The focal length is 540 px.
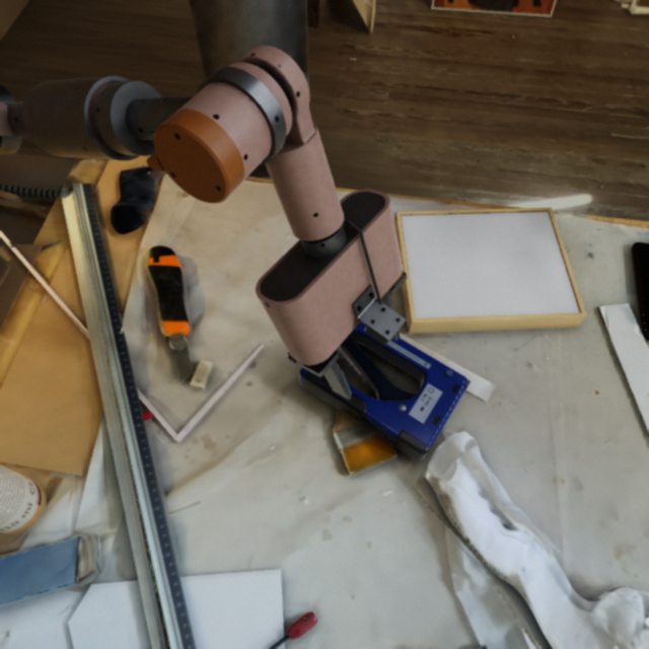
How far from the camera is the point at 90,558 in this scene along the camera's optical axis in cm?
52.6

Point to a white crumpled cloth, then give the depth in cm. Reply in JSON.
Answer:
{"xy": [474, 494], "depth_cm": 56.3}

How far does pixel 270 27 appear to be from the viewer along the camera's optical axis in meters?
0.678

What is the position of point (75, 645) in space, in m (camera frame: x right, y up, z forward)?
(-0.235, -0.303, 0.506)

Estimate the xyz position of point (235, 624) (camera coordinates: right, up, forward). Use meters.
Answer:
(-0.085, -0.288, 0.515)

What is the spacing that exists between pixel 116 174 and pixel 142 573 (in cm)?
55.5

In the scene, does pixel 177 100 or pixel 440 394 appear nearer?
pixel 177 100

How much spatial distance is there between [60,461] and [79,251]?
28.0 cm

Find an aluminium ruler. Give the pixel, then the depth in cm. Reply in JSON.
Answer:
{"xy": [157, 599], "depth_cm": 51.7}

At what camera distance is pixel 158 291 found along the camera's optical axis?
681 mm

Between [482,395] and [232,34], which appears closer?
[482,395]

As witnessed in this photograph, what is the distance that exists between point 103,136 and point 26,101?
95mm

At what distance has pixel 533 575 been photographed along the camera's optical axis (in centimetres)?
52.2

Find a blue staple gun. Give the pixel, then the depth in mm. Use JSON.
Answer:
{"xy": [386, 416], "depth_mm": 586}

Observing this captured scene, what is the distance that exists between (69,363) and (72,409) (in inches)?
2.37

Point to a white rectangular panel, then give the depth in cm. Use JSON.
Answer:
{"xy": [442, 283], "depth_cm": 68.2}

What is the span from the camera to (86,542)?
53.3 cm

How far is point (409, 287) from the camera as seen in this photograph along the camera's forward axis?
67.6cm

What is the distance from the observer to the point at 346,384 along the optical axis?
53.2 cm

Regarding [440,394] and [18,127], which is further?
[440,394]

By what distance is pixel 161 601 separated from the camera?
1.687 feet
